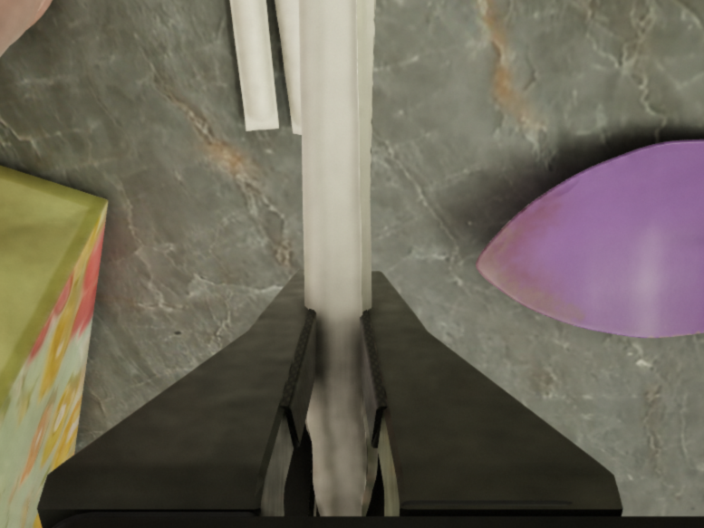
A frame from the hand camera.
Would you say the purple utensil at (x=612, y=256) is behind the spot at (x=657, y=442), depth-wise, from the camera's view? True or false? False.
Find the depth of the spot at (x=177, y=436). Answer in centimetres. 9.9
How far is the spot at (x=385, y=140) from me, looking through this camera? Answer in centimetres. 32.1
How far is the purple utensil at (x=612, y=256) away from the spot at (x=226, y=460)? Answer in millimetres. 249
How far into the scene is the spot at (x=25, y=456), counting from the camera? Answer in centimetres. 35.3
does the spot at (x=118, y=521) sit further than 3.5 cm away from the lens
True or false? True.
